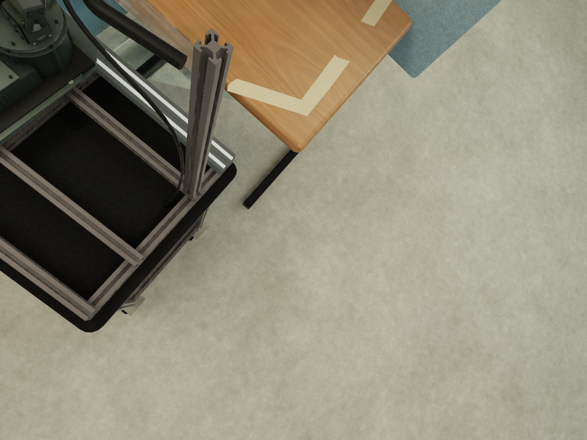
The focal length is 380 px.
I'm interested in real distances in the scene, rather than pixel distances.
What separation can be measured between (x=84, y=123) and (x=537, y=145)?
1900 millimetres

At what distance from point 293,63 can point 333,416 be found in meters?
1.122

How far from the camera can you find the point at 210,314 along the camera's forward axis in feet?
4.047

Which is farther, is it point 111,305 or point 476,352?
point 476,352

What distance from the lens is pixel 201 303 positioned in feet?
4.041

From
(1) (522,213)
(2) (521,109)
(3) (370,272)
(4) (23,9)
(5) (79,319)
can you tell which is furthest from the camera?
(2) (521,109)

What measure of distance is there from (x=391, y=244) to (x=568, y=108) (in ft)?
4.129

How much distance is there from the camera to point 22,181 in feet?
1.898

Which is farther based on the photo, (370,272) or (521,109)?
(521,109)

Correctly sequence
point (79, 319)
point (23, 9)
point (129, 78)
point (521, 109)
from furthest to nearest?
point (521, 109) → point (79, 319) → point (23, 9) → point (129, 78)

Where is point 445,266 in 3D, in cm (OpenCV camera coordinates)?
(60.7, 18.6, 152.5)

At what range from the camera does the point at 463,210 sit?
1.601 metres

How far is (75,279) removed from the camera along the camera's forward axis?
57.5 centimetres

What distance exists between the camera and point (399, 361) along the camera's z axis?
1.394 m

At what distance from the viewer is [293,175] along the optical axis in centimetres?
140.7

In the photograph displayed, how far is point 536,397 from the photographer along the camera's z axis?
1.536 meters

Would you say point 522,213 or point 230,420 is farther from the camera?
point 522,213

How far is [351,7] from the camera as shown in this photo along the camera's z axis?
76.8cm

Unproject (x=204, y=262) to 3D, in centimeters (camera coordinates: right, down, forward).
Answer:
(-29.1, 14.0, 125.8)

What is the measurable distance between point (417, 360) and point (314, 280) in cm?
49.2

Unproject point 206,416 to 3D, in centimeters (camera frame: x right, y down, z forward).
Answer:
(-26.7, 60.3, 117.6)

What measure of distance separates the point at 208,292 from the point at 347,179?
663mm

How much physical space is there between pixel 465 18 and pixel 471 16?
0.013 metres
